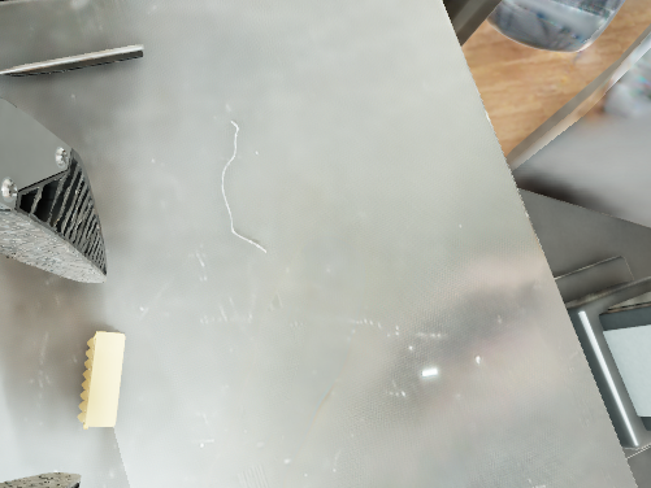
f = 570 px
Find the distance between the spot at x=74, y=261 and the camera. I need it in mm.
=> Approximately 166 mm
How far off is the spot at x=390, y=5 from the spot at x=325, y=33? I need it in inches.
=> Approximately 1.5 in
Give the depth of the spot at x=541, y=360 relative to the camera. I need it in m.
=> Approximately 0.258 m
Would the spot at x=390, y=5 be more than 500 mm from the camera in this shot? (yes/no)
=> No
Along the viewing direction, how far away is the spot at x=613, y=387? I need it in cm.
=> Approximately 68.3 cm
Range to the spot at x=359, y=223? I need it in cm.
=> Approximately 25.0 cm
